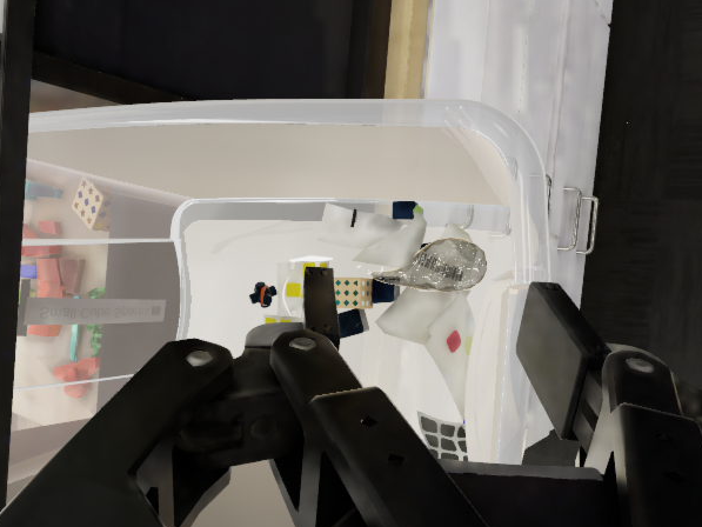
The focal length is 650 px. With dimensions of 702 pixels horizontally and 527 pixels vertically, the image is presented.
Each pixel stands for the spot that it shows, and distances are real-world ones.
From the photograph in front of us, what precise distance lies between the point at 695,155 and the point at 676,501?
1.37 m

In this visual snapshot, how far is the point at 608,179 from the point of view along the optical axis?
137.1cm

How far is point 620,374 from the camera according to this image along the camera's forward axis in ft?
0.40

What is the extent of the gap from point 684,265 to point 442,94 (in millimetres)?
799

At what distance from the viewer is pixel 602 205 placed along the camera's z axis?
1.38 metres

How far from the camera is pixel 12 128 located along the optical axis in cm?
35.3

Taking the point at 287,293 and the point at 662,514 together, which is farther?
the point at 287,293

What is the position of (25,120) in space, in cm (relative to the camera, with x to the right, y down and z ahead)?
(-18.4, -8.0, 35.8)

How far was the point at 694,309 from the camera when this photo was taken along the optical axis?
4.184 ft

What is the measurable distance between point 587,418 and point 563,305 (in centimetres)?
2.9

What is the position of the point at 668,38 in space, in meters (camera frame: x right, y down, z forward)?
(0.617, -0.438, 1.320)

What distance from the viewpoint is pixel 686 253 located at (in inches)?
50.69

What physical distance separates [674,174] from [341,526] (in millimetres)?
1385

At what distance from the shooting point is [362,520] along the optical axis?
8.6cm

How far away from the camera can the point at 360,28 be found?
0.64 metres

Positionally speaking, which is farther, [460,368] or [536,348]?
[460,368]

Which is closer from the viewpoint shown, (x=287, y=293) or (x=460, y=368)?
(x=460, y=368)
